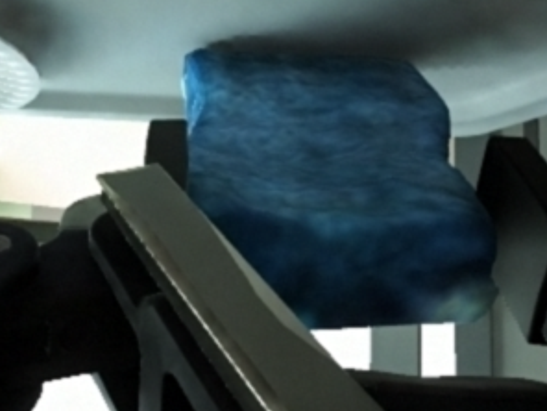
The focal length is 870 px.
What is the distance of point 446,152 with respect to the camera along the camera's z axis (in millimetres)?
199

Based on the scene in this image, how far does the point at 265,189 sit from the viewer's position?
0.163 metres

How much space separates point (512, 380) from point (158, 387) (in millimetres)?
41

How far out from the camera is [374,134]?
0.205m

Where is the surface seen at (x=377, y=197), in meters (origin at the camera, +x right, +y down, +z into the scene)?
(0.019, -0.002, 0.167)

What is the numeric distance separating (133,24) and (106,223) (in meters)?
0.106

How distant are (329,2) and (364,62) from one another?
4.6cm

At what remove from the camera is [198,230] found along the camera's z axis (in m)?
0.104

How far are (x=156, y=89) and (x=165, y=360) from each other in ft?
0.673

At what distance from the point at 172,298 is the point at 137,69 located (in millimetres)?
176

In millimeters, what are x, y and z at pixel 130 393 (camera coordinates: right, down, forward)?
(-20, 26, 121)

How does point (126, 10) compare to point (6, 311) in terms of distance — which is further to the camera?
point (126, 10)

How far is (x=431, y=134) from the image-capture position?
20.6cm

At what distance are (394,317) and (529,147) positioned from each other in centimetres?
3.9

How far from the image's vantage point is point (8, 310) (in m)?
0.113

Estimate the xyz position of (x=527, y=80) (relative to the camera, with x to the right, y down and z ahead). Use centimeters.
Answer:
(7.6, -3.8, 27.3)

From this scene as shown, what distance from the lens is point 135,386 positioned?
0.122 meters

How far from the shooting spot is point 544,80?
0.881ft

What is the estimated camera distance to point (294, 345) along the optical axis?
0.087m
